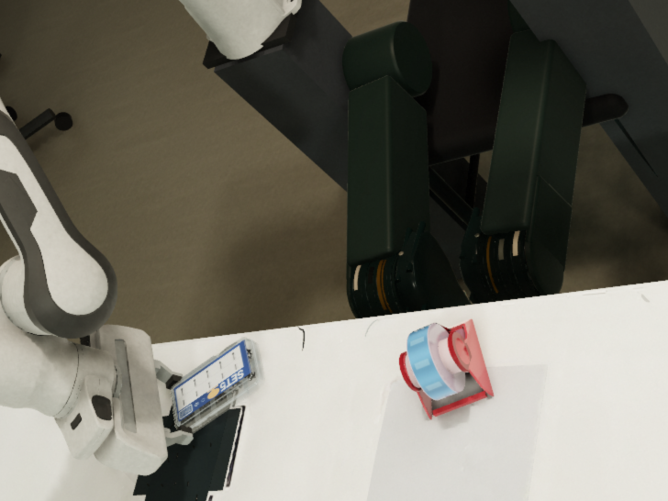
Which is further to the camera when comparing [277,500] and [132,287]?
[132,287]

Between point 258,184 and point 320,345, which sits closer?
point 320,345

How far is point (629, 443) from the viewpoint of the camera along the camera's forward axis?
95.3 centimetres

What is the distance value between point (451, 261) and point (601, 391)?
1092mm

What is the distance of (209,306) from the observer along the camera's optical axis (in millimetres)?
2558

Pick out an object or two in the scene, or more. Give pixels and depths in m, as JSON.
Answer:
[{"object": "tape", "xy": [427, 369], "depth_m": 1.033}]

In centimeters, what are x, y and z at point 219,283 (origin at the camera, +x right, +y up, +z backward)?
(-28.0, -8.2, -257.7)

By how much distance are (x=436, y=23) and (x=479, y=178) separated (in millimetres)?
339

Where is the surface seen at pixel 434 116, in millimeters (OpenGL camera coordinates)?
(166, 220, -1734)

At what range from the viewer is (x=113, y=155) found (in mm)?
3160

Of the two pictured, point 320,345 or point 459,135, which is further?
point 459,135

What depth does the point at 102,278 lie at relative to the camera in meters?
1.117

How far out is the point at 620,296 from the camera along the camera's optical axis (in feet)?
3.384

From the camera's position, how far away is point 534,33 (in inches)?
57.19

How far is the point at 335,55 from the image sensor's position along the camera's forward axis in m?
1.699

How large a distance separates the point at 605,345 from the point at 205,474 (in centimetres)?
50.4

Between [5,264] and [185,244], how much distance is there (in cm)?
154.2

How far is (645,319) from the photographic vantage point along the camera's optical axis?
3.292 ft
